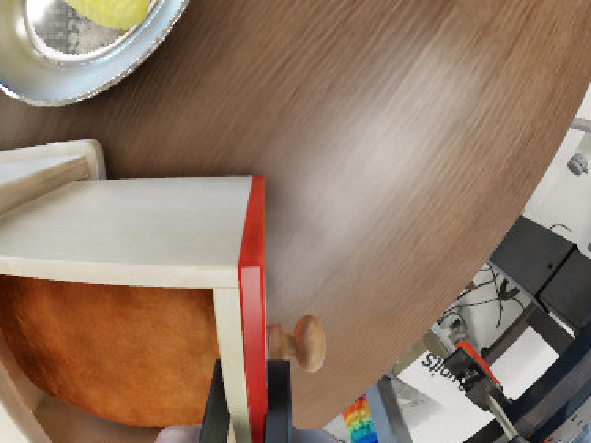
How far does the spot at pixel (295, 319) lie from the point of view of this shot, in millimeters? 183
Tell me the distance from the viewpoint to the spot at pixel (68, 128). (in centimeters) 14.1
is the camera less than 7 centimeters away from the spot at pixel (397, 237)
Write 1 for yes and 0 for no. 0
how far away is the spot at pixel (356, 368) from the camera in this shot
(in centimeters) 19.9
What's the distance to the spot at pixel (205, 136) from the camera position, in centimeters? 14.8
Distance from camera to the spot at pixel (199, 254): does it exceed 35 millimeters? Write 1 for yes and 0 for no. 1
